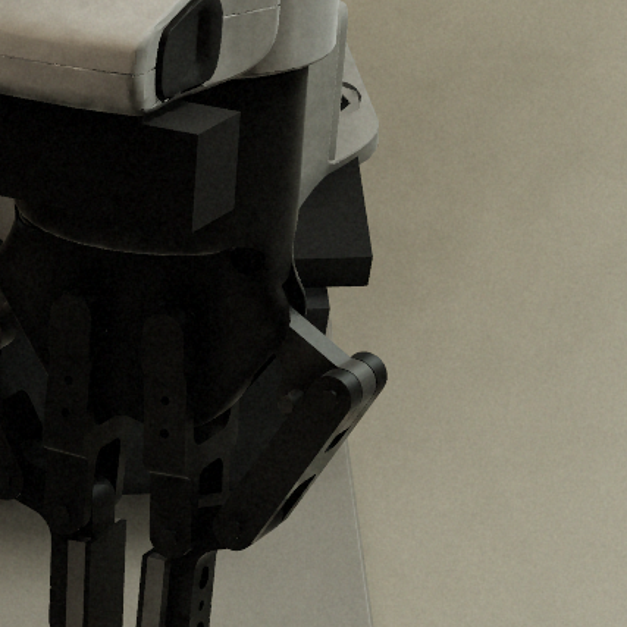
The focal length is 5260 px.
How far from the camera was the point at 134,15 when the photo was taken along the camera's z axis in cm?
127.7

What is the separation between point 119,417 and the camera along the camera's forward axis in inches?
55.07

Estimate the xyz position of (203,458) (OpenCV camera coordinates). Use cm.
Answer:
(-2.9, 3.8, 138.0)

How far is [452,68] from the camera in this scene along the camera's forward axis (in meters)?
2.167

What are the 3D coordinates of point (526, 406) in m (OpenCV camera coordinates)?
(0.083, 0.036, 2.066)

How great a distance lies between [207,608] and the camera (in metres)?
1.403

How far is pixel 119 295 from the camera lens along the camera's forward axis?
1371 millimetres

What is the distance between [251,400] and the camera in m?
1.971

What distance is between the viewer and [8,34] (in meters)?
1.277

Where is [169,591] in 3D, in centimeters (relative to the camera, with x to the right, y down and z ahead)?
(-3.8, 7.3, 139.2)

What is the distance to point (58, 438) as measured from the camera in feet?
4.535

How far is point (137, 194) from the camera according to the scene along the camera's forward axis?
1.285 meters
